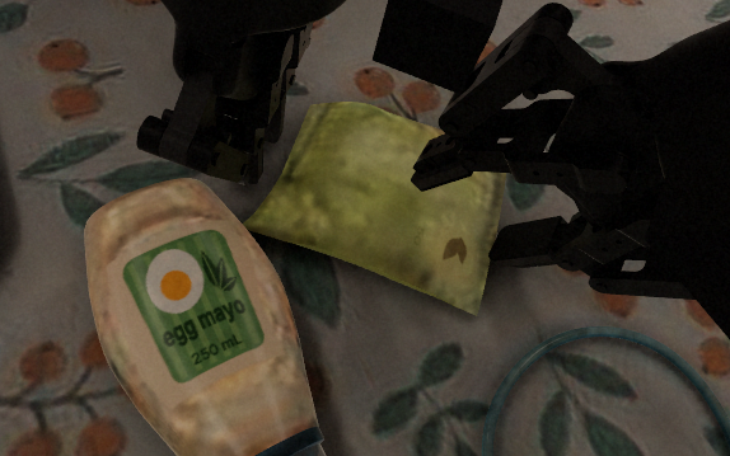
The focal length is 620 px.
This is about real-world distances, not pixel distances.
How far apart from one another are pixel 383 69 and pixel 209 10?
0.190 m

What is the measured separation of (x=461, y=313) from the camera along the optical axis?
11.91 inches

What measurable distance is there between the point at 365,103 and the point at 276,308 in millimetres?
133

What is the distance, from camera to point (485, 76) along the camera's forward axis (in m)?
0.211

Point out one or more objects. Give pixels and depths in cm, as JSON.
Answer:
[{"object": "mayonnaise bottle", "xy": [169, 316], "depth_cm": 23.6}]

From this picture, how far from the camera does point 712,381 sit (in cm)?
31.1

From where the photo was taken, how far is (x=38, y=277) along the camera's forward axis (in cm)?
27.6

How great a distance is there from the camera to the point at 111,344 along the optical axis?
23.7 cm

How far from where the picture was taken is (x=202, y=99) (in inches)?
7.94

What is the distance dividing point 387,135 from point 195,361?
0.499ft

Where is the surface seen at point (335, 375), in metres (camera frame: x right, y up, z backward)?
(-0.013, -0.067, -0.280)

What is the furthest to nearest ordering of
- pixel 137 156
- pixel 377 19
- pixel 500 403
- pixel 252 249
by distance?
pixel 377 19 > pixel 137 156 > pixel 500 403 > pixel 252 249

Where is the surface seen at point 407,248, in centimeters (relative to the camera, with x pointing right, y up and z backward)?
(2.1, -1.0, -29.8)

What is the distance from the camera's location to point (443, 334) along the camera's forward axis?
0.973 ft

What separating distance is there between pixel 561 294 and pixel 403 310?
85mm

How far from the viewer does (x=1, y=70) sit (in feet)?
1.031

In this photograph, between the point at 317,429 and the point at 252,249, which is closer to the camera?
the point at 317,429

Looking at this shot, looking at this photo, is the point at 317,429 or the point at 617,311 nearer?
the point at 317,429
